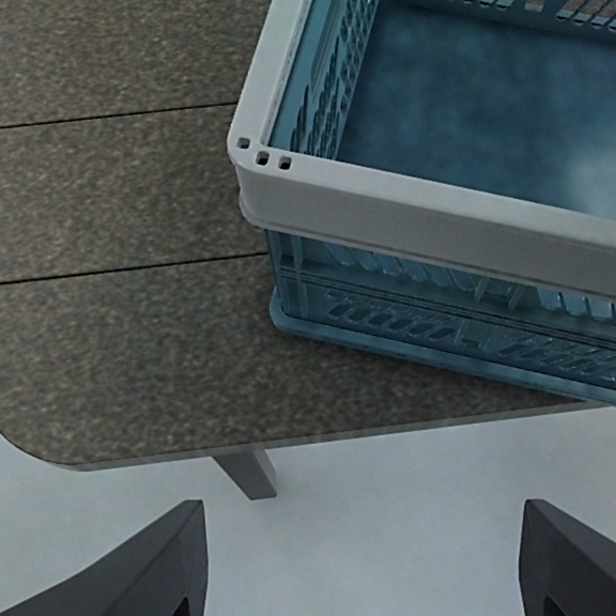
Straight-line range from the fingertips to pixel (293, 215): 0.142 m.
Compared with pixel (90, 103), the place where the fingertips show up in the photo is lower.
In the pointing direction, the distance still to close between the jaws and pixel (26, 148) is 0.299 m.
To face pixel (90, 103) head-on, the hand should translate 0.131 m left and 0.021 m up.
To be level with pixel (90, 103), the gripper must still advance 0.317 m.
